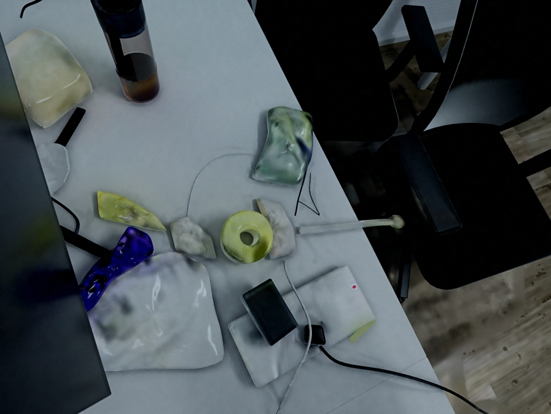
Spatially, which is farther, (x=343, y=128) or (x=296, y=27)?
(x=296, y=27)

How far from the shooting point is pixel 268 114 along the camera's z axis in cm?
67.0

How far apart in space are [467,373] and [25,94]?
1625 millimetres

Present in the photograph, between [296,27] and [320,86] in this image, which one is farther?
[296,27]

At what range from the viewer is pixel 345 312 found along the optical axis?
554mm

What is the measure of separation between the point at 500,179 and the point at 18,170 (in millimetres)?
1247

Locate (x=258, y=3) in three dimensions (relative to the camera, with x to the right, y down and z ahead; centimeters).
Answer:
(-5.6, -64.5, 108.1)

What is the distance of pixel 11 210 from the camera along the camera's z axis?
0.34 meters

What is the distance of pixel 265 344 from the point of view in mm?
515

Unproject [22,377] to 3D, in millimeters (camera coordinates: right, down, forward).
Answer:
(-189, 127, 255)

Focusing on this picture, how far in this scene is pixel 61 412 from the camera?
286mm

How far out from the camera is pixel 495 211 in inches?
41.55

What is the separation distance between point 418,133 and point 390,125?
22.3 centimetres

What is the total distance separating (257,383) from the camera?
495 mm

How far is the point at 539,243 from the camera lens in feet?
3.41

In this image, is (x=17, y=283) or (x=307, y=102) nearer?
(x=17, y=283)

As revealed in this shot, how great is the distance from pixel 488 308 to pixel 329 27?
1.31 m
